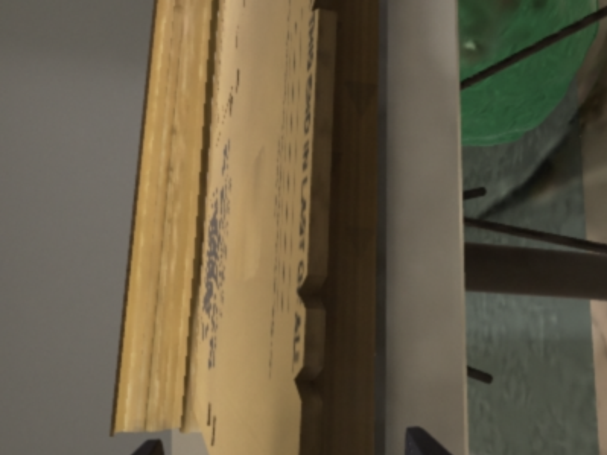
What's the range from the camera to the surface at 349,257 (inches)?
6 inches
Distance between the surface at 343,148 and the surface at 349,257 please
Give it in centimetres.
3 centimetres
